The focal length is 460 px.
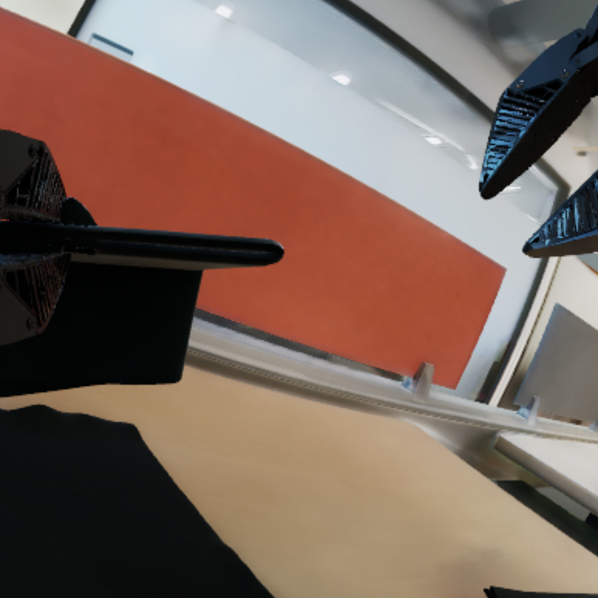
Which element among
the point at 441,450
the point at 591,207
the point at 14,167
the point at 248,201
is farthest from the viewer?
the point at 441,450

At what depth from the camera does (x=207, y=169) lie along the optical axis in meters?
0.670

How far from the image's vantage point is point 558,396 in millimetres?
1323

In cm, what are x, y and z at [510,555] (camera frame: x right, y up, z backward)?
(26.0, -31.2, -46.8)

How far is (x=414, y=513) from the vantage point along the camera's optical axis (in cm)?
50.8

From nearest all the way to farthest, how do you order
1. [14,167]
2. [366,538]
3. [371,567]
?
[14,167]
[371,567]
[366,538]

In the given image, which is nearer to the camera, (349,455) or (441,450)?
(349,455)

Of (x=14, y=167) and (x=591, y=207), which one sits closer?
(x=14, y=167)

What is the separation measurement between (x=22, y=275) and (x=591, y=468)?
1.362m

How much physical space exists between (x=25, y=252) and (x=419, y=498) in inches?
21.91

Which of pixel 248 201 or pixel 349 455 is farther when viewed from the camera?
pixel 248 201

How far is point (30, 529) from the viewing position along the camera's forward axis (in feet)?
0.740

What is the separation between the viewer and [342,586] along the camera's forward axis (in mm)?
324

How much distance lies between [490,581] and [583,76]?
45.2 centimetres

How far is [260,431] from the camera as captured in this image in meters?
0.570

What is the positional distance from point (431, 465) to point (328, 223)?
0.441 m

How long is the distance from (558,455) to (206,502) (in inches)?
43.01

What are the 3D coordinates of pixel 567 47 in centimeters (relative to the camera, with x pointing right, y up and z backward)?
(13.6, 11.2, -17.6)

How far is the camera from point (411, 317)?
0.928m

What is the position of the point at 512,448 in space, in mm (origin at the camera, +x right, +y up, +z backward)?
(525, -378, -1031)

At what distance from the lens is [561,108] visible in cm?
18.7

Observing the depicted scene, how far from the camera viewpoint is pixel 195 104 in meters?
0.634

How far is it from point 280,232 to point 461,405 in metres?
0.629
